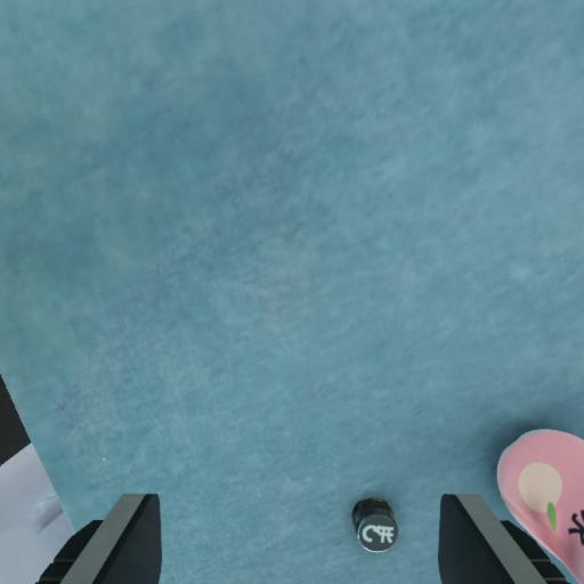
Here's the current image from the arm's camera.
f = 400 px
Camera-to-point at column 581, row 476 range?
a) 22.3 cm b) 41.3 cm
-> a
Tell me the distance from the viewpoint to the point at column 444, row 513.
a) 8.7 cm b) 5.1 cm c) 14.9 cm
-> a
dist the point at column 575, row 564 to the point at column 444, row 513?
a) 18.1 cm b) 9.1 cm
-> a
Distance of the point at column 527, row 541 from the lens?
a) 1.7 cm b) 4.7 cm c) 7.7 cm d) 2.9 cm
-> c
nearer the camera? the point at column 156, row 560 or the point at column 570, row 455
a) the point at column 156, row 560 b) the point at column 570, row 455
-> a
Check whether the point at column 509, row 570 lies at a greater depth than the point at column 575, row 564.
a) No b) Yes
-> a
